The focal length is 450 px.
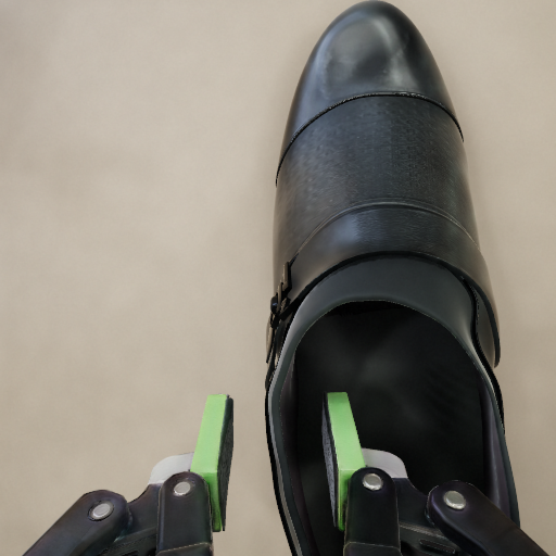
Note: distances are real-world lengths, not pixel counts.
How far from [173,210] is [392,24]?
14.8cm

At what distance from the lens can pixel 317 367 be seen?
19.3 cm

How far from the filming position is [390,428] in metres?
0.18

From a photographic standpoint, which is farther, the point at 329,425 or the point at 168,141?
the point at 168,141

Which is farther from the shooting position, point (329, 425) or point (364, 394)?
point (364, 394)

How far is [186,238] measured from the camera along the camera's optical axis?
0.843 ft

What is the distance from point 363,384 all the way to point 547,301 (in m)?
0.09

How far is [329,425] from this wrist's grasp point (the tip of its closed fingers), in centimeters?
2.8

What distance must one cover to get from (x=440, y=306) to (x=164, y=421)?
178 millimetres

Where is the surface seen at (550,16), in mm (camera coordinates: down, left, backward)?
(-127, -132, -217)

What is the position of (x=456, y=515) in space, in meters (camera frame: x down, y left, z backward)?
(0.055, -0.041, -0.103)

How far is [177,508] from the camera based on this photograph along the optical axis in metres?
0.11

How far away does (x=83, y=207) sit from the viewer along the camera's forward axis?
28.2 centimetres

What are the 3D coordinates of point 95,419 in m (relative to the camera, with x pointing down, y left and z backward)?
(0.081, 0.105, -0.256)

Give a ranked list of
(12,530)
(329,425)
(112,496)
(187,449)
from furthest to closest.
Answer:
(12,530)
(187,449)
(329,425)
(112,496)

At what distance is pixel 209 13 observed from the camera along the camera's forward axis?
0.909 ft

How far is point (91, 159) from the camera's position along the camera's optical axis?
0.29 metres

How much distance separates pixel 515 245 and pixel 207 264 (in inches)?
6.10

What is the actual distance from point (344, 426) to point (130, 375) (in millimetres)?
156

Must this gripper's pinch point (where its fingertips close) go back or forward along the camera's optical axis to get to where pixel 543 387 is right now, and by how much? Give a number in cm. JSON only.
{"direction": "forward", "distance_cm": 3.4}

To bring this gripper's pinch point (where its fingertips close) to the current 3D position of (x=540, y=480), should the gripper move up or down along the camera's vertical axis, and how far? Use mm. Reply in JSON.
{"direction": "down", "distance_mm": 36}

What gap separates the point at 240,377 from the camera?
23.4 cm

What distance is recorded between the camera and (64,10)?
0.31 meters

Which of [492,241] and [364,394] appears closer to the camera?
[364,394]

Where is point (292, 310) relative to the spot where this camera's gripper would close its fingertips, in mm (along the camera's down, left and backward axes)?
(-39, -5, 15)

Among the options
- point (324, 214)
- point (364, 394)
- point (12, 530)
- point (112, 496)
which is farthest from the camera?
point (12, 530)

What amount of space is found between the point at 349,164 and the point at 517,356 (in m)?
0.11
